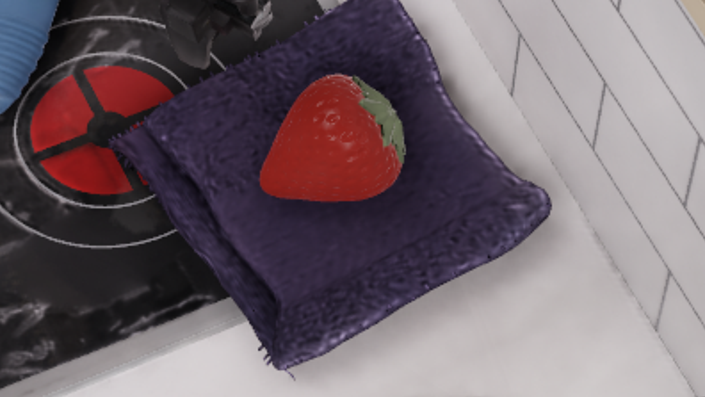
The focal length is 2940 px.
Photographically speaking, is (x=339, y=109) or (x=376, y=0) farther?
(x=376, y=0)

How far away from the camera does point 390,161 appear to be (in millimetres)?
921

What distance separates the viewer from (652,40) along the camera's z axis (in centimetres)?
85.2

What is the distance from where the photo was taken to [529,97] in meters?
0.97

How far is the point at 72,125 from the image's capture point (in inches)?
38.12

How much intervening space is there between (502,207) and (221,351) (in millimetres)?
101

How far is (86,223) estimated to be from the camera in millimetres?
949

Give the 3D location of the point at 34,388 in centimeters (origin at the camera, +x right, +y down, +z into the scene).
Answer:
(-9.9, 5.9, 91.6)

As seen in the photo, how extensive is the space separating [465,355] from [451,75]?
10.7 centimetres

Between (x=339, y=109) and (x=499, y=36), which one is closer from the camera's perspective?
(x=339, y=109)

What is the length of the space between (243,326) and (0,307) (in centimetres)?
7.7

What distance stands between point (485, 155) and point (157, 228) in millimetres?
108

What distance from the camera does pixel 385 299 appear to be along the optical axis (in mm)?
923

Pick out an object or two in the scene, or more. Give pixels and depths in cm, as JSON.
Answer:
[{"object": "red toy food", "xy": [351, 132], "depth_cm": 91.2}, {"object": "purple towel", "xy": [362, 275], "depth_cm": 92.5}]

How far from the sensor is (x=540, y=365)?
0.93 m

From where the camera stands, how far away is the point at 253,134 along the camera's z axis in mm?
952

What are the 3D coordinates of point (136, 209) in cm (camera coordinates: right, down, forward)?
(-7.0, 0.3, 95.2)
